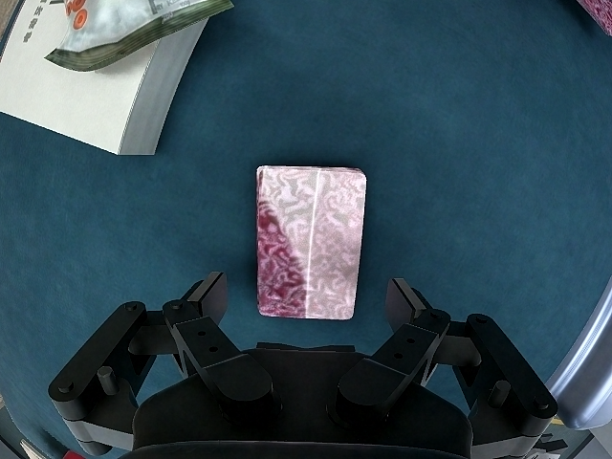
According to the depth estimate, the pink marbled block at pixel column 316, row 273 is 16.0 centimeters from the camera.
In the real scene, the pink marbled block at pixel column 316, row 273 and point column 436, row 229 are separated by 7.9 centimeters, point to point.
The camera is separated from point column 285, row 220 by 15.3 centimeters.
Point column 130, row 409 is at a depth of 5.5 centimeters.
